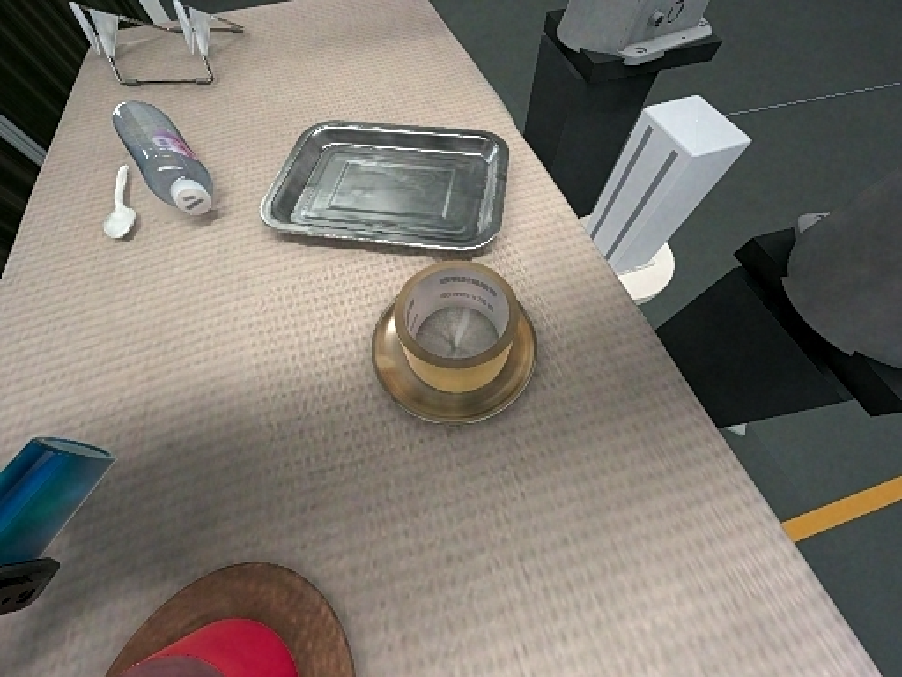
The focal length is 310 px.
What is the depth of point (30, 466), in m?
0.170
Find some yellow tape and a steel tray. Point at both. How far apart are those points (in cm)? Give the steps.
Yellow tape: pixel (473, 293), depth: about 26.8 cm
Steel tray: pixel (465, 168), depth: about 37.5 cm
Gap across the image: about 16.7 cm
Depth gap = 37.5 - 26.8 = 10.7 cm
Straight-line distance = sqrt(gap across the image^2 + depth gap^2) = sqrt(16.7^2 + 10.7^2) = 19.8 cm
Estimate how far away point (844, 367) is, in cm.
25.2
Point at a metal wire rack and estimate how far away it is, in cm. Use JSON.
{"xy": [106, 23], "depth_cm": 49.4}
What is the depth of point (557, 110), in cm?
52.4
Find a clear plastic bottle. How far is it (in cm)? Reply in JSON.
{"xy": [168, 157], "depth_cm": 31.4}
